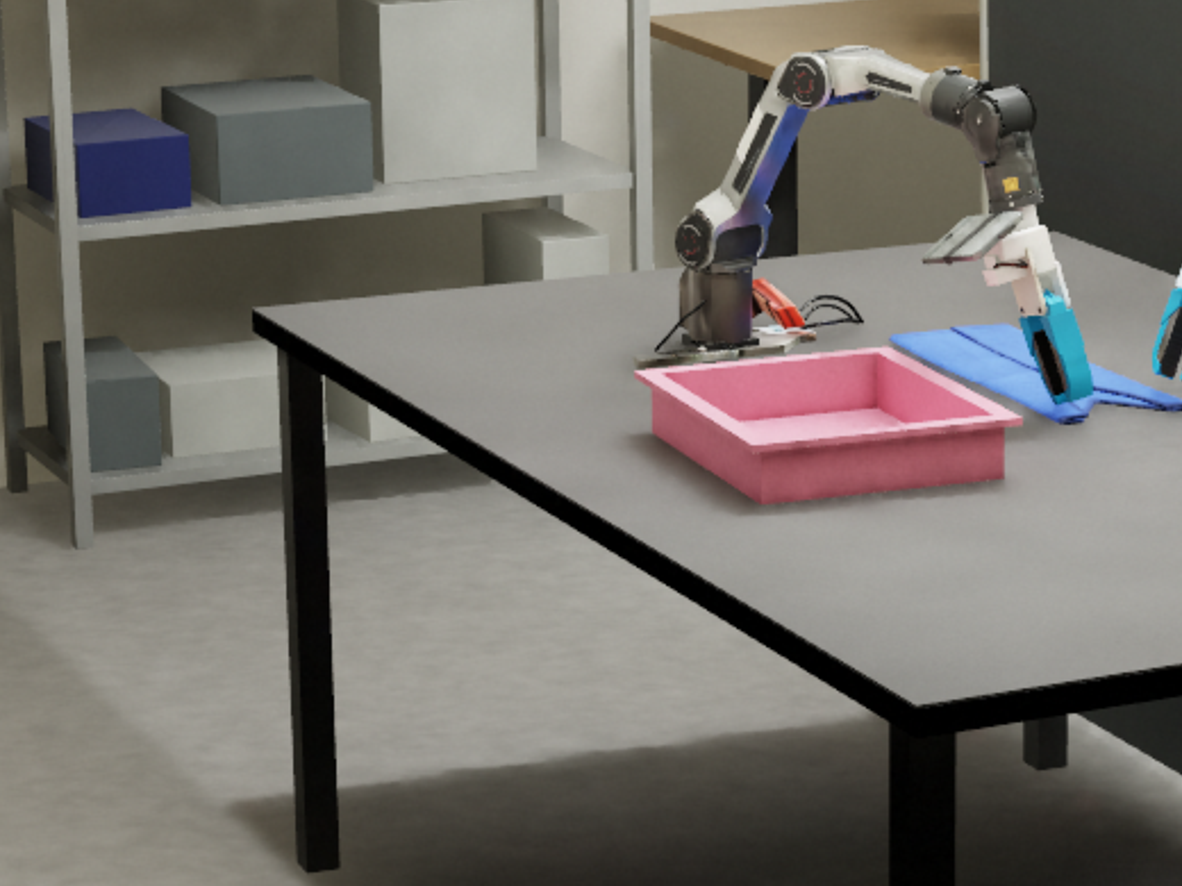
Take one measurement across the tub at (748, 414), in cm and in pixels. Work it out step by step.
True size ≈ 37.5 cm
Edges: (666, 440), (1004, 408)
Size in the image = √((1004 - 666)² + (440 - 408)²) = 340 px
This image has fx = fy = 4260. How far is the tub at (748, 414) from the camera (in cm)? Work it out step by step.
Depth = focal length × true size / size in the image = 4260 × 37.5 / 340 = 469.9 cm
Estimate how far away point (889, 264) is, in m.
5.461
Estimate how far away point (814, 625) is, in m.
3.910
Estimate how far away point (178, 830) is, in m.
5.586
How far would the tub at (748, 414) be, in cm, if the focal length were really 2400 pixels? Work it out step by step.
Depth = focal length × true size / size in the image = 2400 × 37.5 / 340 = 264.7 cm
